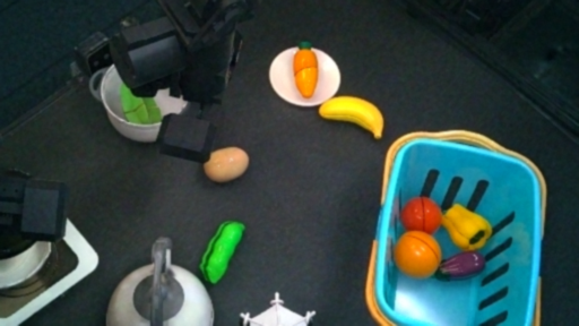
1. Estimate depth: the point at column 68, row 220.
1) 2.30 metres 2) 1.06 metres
2
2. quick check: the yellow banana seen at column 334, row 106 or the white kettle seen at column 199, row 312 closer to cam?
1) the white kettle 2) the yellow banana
1
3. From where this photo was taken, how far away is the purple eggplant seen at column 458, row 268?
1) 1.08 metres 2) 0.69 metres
1
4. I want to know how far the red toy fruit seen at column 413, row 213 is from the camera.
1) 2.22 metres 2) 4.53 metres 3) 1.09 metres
3
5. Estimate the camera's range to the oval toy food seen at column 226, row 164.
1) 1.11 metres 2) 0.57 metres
1
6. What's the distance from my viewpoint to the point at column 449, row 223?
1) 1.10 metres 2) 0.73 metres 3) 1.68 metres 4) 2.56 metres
1
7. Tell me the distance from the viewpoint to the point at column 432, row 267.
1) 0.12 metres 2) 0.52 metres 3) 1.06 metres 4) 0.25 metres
3
